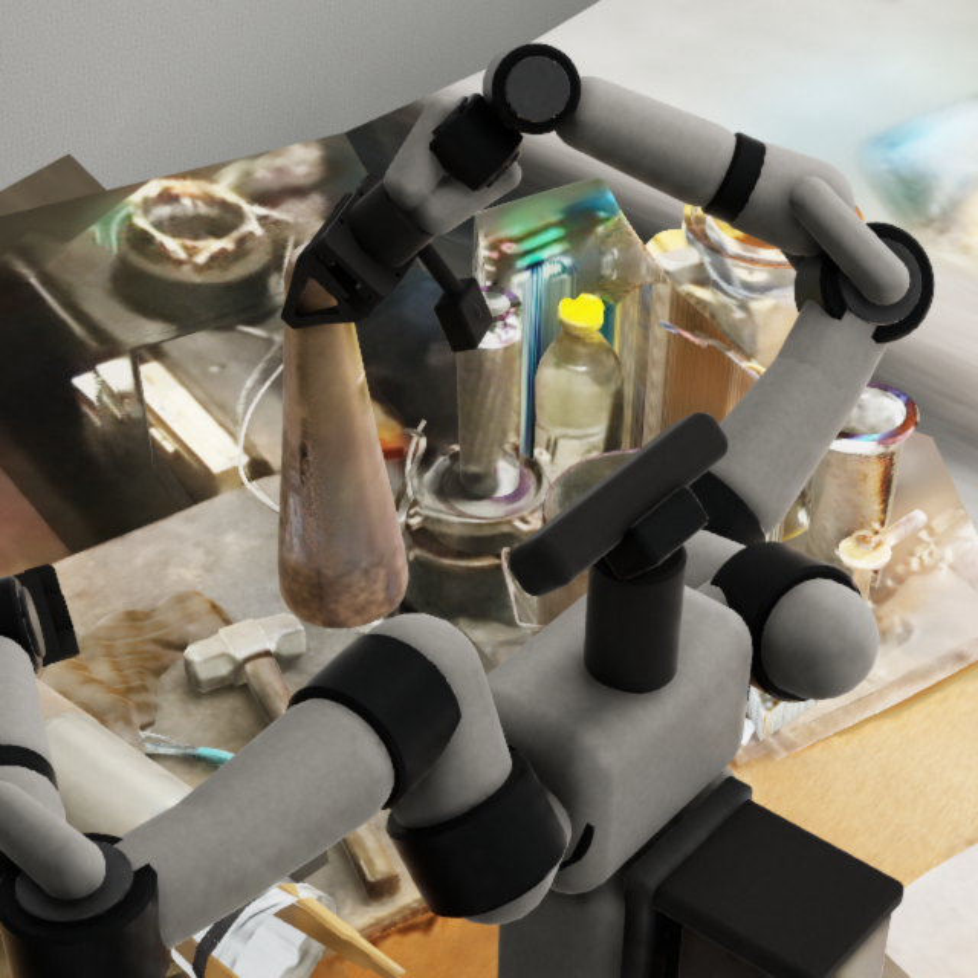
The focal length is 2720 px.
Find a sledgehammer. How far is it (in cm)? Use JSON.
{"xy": [231, 654], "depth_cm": 231.9}
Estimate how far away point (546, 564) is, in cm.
158.7
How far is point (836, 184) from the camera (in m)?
1.95
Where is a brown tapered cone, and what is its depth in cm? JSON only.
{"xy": [327, 578], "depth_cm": 215.7}
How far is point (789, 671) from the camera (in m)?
1.77
